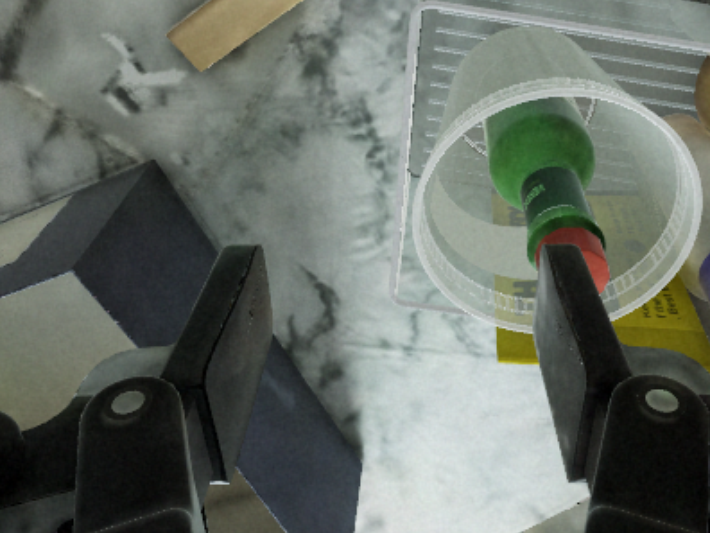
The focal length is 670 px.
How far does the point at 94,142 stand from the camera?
1.408 ft

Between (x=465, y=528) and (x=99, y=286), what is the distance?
413mm

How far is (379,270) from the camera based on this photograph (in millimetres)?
460

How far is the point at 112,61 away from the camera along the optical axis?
0.396m

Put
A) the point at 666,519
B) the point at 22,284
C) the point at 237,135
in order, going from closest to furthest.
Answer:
1. the point at 666,519
2. the point at 22,284
3. the point at 237,135

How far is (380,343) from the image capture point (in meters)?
0.499

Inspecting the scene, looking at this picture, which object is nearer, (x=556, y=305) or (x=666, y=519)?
(x=666, y=519)

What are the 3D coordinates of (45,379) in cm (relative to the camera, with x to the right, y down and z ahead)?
(-23.8, 8.6, 55.5)

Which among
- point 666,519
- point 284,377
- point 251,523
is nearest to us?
point 666,519

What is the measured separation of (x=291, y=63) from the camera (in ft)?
1.255

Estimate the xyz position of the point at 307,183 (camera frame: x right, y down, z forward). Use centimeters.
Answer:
(-2.9, -5.3, 42.8)

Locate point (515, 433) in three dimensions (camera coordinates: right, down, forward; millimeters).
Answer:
(128, 131, 538)

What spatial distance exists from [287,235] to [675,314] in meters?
0.248

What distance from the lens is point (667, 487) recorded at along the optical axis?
0.237ft

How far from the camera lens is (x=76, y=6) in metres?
0.379

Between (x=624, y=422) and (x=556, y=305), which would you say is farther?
(x=556, y=305)

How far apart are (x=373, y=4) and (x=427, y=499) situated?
1.383ft

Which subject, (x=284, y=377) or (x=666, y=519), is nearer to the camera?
(x=666, y=519)

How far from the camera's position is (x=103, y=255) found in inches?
14.17

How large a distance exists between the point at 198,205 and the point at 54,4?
0.141m

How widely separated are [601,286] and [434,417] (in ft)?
1.090

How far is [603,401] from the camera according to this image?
0.297 ft
